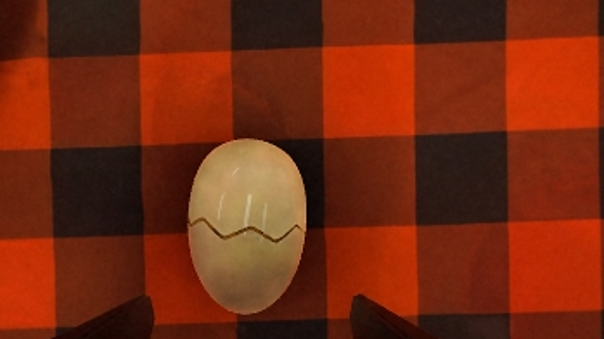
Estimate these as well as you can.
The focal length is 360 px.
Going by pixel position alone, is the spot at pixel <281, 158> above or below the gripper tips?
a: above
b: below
a
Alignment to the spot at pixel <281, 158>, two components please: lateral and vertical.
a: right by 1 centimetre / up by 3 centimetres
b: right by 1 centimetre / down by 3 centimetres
a
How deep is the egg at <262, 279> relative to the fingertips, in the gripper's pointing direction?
1 centimetre
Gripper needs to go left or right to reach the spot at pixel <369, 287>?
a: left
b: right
b
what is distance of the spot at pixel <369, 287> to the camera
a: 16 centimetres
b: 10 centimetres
a
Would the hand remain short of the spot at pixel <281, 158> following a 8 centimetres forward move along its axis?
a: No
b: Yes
a
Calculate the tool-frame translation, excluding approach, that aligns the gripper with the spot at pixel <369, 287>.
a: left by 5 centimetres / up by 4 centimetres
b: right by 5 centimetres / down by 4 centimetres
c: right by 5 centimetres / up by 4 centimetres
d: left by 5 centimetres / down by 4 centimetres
b
